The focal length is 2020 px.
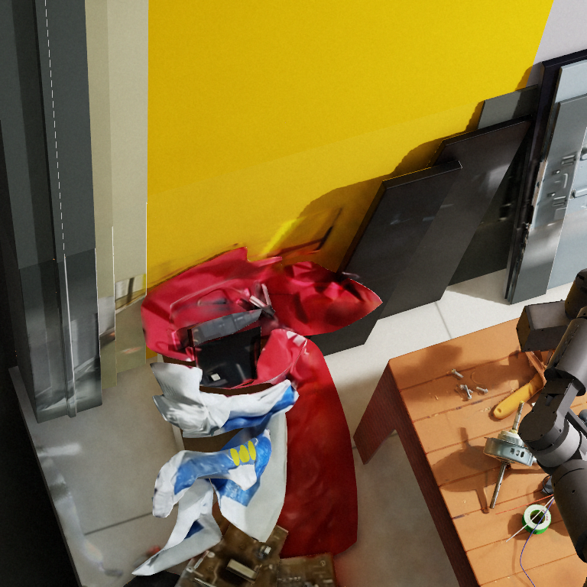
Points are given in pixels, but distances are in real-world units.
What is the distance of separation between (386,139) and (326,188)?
0.468 feet

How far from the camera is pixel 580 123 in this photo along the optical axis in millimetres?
3288

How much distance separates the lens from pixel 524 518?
3.151m

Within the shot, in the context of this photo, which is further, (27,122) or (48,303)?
(48,303)

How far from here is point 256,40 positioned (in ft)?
9.155

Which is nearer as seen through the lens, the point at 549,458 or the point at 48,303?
the point at 549,458

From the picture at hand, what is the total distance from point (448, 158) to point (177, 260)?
473 millimetres

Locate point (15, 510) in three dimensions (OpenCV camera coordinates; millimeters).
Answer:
(-510, 400, 3708)

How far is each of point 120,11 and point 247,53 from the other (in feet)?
0.904

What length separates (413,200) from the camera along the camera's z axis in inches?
130.20

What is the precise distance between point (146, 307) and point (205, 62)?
2.249 feet

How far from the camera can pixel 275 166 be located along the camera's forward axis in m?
3.146

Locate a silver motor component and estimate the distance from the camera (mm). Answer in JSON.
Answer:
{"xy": [510, 449], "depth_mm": 3142}

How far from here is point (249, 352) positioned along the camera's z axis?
341.2 cm

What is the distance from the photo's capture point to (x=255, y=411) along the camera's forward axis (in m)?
3.399

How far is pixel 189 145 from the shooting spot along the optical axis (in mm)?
2988

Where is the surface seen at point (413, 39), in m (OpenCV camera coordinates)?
(0.175, -0.371, 2.946)

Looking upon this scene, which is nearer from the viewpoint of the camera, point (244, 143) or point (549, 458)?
point (549, 458)
